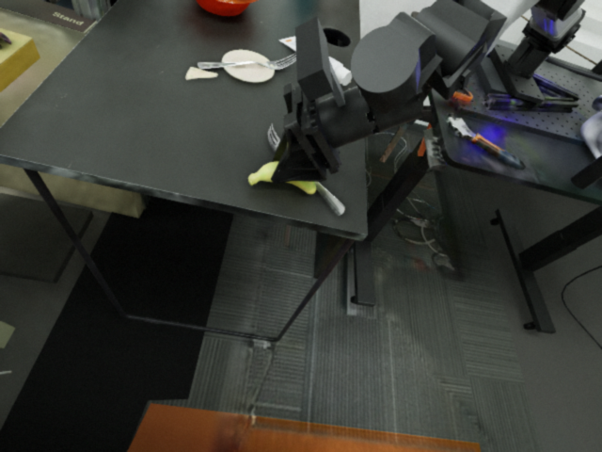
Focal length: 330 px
**Is the yellow banana toy at [260, 175] located more distant from the camera compared to the cream flat disc at [266, 73]? True or false?**
false

**Can you tell how far the spot at pixel [245, 339] is from the camera? Measure in millimetres.**
approx. 1060 mm

**Find the depth of the orange handled wrench at [501, 155]. Measure in millimetres.**
approx. 609 mm

**Is the gap between the camera and the spot at pixel [82, 96] smaller than 200 mm? True or false?**
false

**Is the spot at pixel [467, 409] more than 2000 mm from where the picture was taken? True or false?**
false

**Can you tell if the spot at pixel [150, 110] is closer to the camera than the spot at pixel [265, 325]? True or false?**
true

